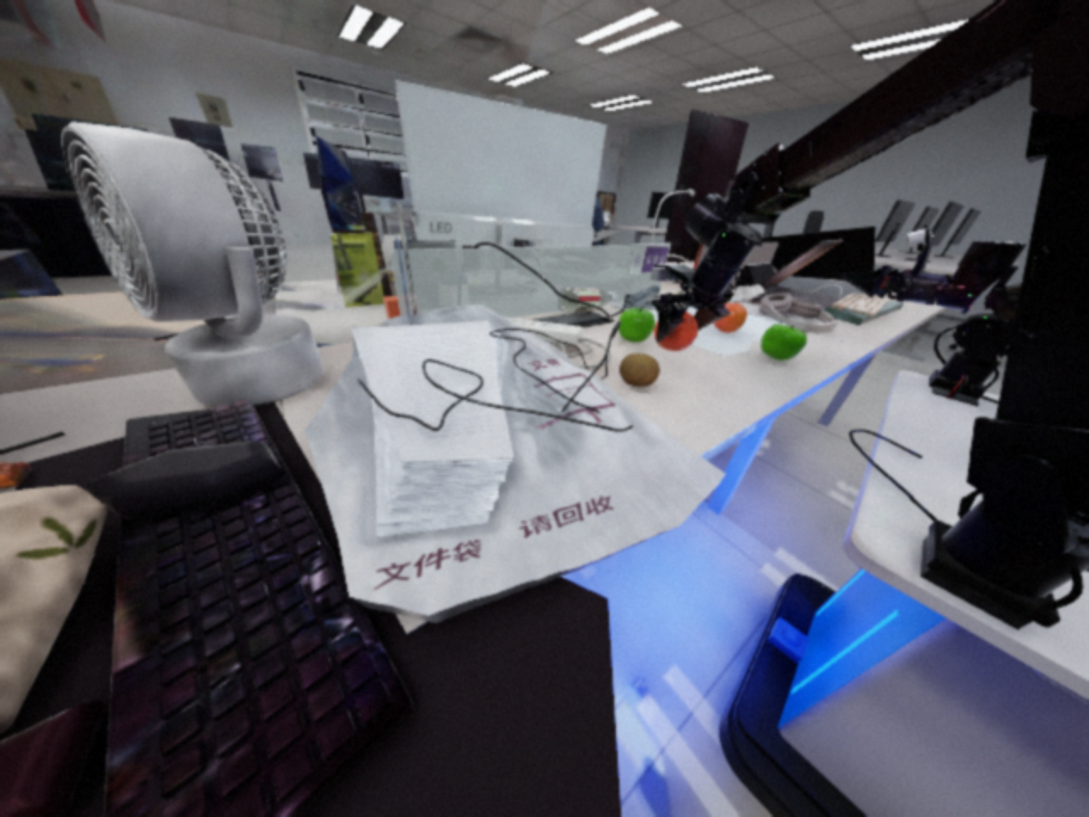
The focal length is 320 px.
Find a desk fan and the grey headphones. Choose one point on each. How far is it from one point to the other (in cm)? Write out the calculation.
Desk fan: pixel (211, 271), depth: about 34.8 cm
Grey headphones: pixel (776, 308), depth: about 98.9 cm
Difference in the image plane: about 108.3 cm
Depth difference = 98.9 - 34.8 = 64.1 cm
Straight-line distance = sqrt(difference in the image plane^2 + depth difference^2) = sqrt(108.3^2 + 64.1^2) = 125.8 cm
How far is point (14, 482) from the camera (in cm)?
30.8
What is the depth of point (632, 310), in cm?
72.6
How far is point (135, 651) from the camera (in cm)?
20.0
